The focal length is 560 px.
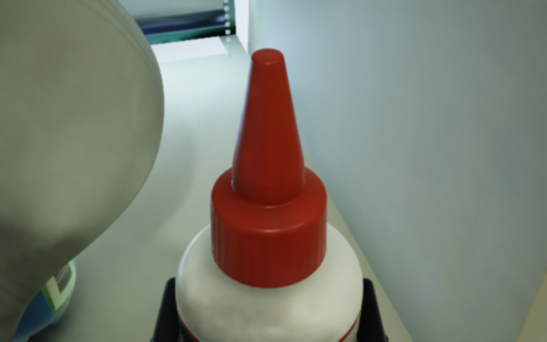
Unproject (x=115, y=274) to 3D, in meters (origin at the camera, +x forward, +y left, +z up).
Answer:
(0.340, 0.095, -0.063)

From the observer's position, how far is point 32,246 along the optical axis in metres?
0.196

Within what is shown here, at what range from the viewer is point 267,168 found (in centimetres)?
9.9

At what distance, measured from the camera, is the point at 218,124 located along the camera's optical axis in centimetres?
46.9

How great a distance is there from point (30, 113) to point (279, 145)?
133mm

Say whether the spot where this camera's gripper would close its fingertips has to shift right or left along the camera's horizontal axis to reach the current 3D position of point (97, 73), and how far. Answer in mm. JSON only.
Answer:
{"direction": "left", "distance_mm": 63}

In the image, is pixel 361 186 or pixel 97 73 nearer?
pixel 97 73

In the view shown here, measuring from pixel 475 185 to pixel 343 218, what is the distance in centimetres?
16.4

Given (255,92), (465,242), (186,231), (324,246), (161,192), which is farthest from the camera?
(161,192)

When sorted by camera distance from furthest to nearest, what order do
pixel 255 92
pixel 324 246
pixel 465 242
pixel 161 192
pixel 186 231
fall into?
pixel 161 192 > pixel 186 231 > pixel 465 242 > pixel 324 246 > pixel 255 92

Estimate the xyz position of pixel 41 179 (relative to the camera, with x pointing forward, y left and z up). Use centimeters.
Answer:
(19.7, 8.1, -0.3)

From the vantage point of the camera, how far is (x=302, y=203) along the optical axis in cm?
10.5

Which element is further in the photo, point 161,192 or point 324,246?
point 161,192

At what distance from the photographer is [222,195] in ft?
0.353

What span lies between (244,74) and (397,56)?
0.954ft

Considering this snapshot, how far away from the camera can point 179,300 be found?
0.119m

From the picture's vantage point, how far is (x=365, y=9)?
0.286 meters

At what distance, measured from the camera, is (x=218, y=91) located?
0.513 metres

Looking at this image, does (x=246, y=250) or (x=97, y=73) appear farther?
(x=97, y=73)

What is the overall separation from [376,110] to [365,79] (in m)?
0.019

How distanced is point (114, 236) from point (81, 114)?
17.5 centimetres

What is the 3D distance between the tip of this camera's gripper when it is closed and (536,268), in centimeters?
9.8

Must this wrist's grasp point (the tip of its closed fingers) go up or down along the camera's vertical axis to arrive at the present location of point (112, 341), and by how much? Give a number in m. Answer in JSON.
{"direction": "down", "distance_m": 0.056}

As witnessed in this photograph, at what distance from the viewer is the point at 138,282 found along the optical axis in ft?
1.099

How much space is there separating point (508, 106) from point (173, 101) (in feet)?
1.160

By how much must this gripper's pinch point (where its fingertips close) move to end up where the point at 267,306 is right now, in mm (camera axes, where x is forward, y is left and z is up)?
(-43, 0, 9)

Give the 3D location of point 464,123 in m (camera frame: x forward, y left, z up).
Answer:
(0.218, -0.074, 0.018)
